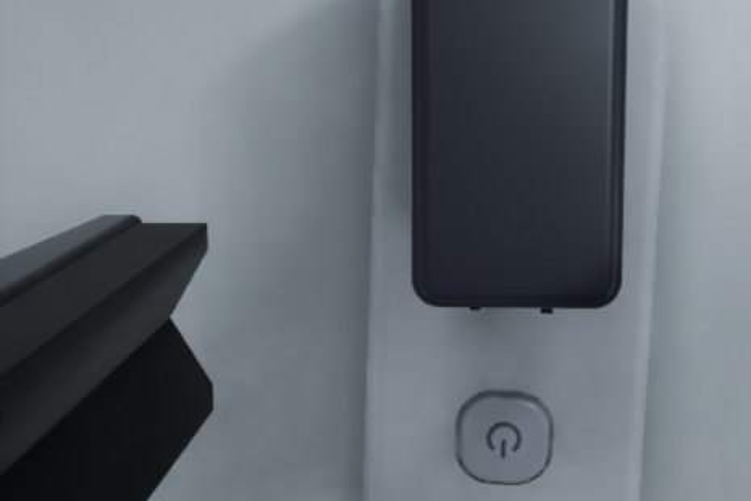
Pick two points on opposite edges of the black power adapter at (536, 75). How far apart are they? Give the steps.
Real size ≈ 2.9 cm
Edges: (410, 75), (626, 75)
Size in pixels = 626 − 410 = 216 px
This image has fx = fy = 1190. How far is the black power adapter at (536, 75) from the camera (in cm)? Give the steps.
Depth = focal length × real size ÷ size in pixels = 1190 × 2.9 ÷ 216 = 16.0 cm
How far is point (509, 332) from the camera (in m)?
0.210
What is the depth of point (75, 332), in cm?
9.2
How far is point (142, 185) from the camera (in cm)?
23.9
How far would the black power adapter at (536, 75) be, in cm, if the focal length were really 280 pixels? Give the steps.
Depth = focal length × real size ÷ size in pixels = 280 × 2.9 ÷ 216 = 3.8 cm
